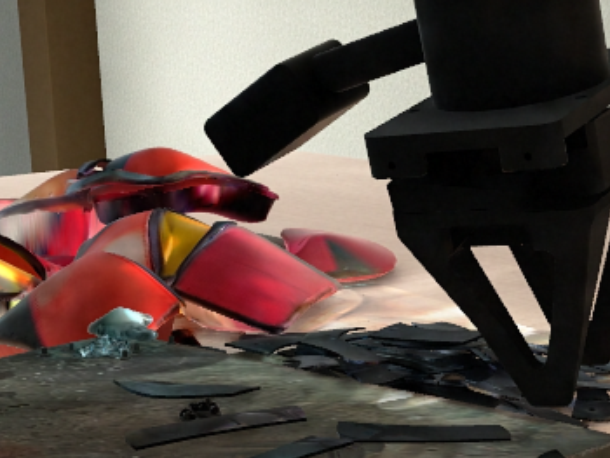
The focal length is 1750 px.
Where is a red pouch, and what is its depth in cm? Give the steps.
Position in the image: (164, 166)
Opposite edges: (70, 186), (261, 184)
Span in pixels = sqrt((261 - 70)^2 + (186 - 184)^2) = 191 px
Real span: about 10.8 cm
Depth = focal length * real span / span in pixels = 1750 * 10.8 / 191 = 99.0 cm
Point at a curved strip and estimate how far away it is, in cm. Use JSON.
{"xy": [142, 389], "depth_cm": 64.5}
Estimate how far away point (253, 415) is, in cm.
60.5
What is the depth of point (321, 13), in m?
2.345
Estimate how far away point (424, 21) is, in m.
0.533
